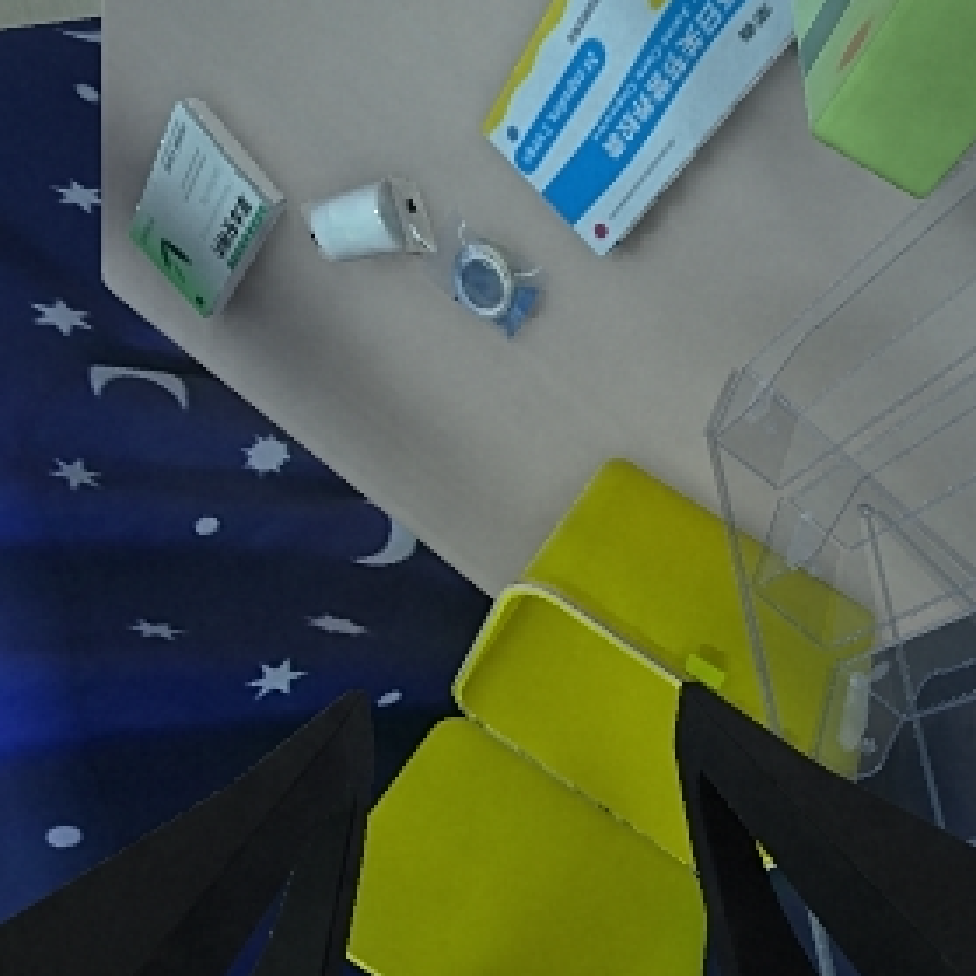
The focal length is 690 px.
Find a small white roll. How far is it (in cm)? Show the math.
Location: (355, 218)
Endpoints: (315, 242), (423, 210)
Span in pixels = sqrt((423 - 315)^2 + (242 - 210)^2) = 113 px
Physical span ≈ 6.7 cm
Depth = focal length * physical span / span in pixels = 690 * 6.7 / 113 = 40.9 cm
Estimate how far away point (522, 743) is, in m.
0.465
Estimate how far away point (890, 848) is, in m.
0.062
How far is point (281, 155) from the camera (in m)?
0.407
